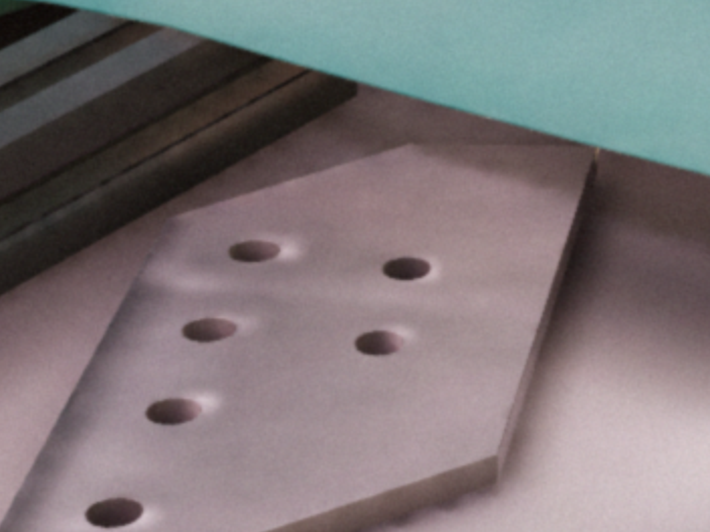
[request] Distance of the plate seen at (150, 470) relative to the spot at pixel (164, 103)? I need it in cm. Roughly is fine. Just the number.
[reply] 7
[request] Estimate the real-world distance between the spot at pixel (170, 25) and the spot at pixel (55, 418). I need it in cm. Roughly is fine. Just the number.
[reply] 7
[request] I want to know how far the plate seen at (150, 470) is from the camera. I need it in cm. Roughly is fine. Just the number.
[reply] 40
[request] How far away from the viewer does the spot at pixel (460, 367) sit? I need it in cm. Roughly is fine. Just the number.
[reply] 41
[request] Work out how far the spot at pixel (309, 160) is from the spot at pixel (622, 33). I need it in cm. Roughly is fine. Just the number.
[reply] 6
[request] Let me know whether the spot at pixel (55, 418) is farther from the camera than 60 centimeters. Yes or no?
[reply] no
